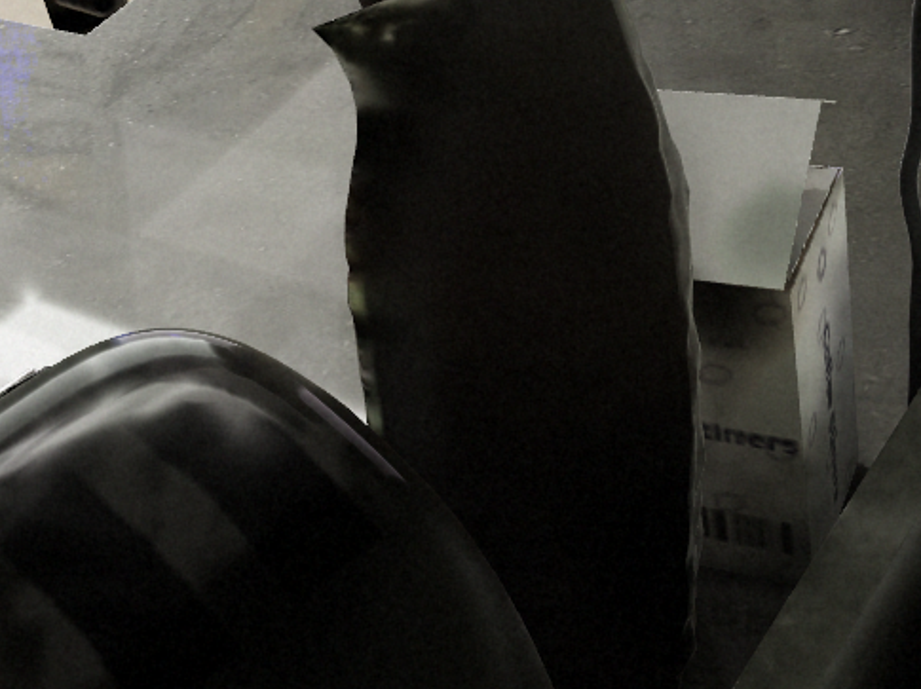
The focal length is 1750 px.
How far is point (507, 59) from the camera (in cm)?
52.7
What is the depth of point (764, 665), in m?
0.496
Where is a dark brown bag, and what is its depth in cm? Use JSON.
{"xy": [509, 346], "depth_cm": 55.7}
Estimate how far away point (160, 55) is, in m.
1.081
